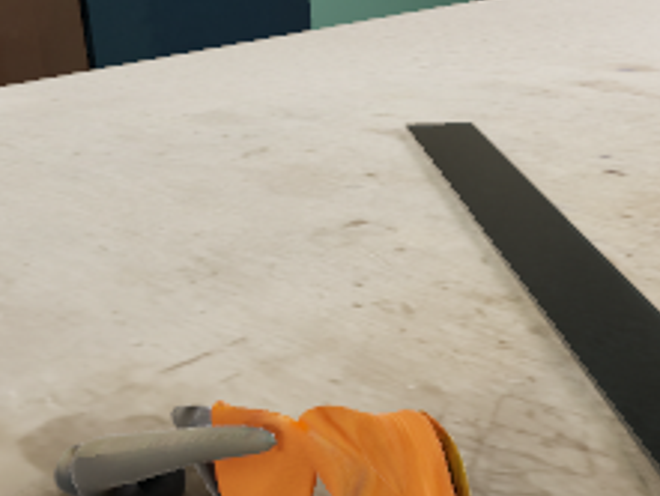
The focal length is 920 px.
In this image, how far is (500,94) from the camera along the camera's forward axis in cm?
118.4

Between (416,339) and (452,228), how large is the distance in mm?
197

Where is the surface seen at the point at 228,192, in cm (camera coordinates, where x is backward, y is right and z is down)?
(-79.7, -9.0, -4.6)

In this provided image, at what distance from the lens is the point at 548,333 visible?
560mm

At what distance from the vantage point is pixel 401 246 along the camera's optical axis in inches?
27.03

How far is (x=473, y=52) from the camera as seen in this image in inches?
57.57

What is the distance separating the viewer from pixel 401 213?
2.480 ft

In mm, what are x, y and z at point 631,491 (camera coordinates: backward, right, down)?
(-413, 128, 107)

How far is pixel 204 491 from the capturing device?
39.1cm

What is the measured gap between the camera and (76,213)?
736 mm

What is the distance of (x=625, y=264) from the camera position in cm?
66.7

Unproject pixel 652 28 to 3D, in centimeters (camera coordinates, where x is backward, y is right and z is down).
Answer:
(-167.9, 51.6, -35.0)

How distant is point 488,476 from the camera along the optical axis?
41.7 cm
